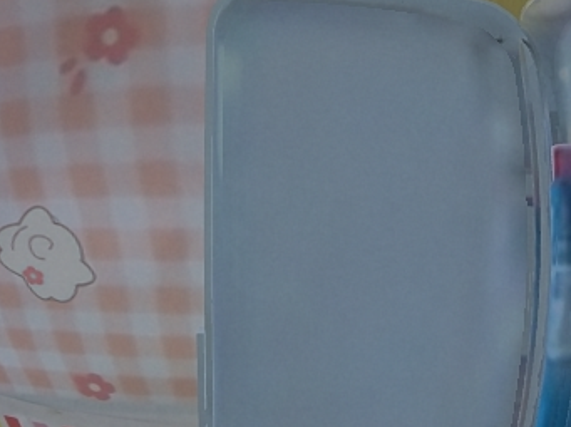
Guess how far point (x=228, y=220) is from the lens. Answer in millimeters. 108 millimeters
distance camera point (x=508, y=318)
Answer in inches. 4.6 inches
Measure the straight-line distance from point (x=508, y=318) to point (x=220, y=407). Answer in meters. 0.085 meters
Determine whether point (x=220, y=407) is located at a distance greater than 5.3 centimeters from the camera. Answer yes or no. yes
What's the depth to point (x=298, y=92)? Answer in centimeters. 11.3 centimeters
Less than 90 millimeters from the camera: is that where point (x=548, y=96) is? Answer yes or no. no
